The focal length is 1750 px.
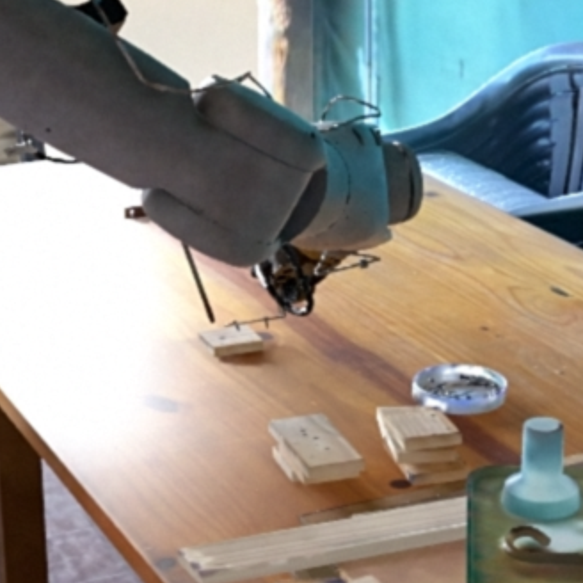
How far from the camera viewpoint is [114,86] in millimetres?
1187

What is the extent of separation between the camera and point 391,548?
1245mm

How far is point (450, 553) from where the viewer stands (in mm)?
1230

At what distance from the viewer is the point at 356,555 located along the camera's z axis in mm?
1237

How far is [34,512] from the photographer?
2.354 meters

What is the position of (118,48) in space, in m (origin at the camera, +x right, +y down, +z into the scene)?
(-0.119, -0.167, 1.202)

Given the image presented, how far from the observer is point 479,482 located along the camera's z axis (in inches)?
37.32

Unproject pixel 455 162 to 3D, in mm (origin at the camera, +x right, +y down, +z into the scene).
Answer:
(255, -200, 2703)

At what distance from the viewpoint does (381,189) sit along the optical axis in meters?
1.438

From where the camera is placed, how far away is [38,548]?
2372mm

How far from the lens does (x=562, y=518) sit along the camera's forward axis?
2.975ft
